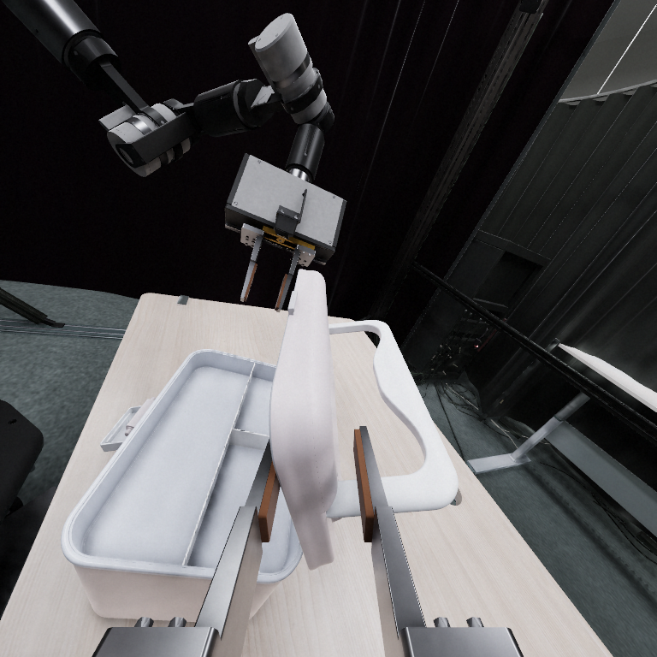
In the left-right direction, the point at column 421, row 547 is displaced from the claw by 13 cm to the right.
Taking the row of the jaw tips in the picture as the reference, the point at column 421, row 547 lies below it.
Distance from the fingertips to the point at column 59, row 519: 31 cm.
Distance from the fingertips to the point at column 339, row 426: 35 cm.
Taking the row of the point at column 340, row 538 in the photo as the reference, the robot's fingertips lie above it.
